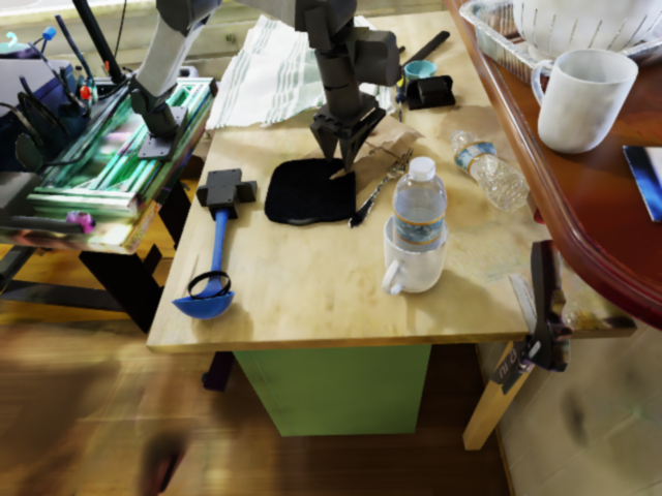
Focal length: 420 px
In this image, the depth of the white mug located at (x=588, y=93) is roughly 44.9 cm.
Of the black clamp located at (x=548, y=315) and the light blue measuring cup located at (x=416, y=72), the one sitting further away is the light blue measuring cup.
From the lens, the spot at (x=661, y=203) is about 45.0 cm away.
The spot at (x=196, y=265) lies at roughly 66.7 cm from the camera.
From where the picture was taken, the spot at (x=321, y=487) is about 126.2 cm away.
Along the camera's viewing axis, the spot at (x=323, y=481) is 127.3 cm out.
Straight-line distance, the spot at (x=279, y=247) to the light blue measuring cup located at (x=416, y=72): 59.0 cm.
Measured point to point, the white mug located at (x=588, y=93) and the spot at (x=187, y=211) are 103.2 cm apart.
